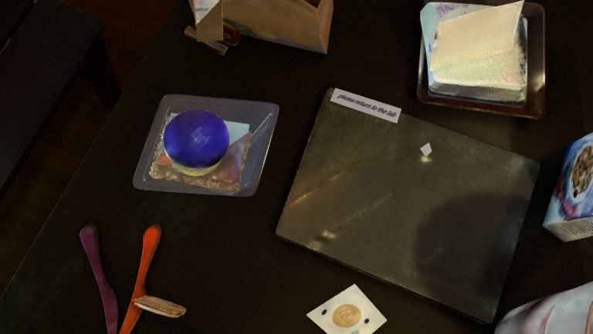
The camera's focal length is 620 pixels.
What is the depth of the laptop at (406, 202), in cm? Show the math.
Actual span ≈ 38.5 cm
Opposite edges: (300, 162), (516, 244)
Apparent span = √((516 - 300)² + (244 - 162)²) = 231 px
Distance = focal length · actual span / apparent span = 620 · 38.5 / 231 = 103.3 cm
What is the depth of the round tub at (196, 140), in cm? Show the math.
Actual span ≈ 9.4 cm
Opposite edges: (163, 139), (229, 139)
Apparent span = 229 - 163 = 66 px
Distance = focal length · actual span / apparent span = 620 · 9.4 / 66 = 88.3 cm
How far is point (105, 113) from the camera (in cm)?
178.5
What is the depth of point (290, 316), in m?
0.965
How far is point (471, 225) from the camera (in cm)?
102.3
